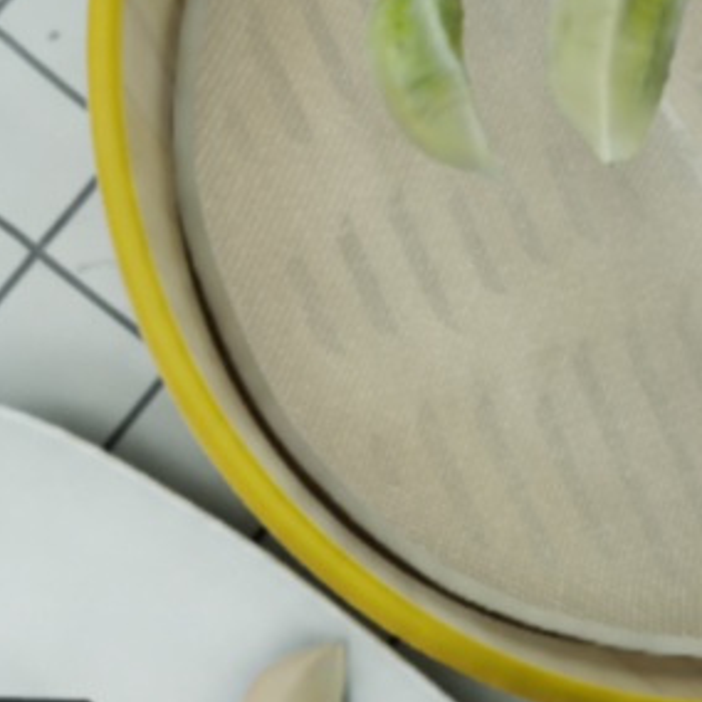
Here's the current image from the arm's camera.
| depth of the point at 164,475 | 22 centimeters. |
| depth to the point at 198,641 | 21 centimeters. |
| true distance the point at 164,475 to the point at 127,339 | 4 centimeters. |
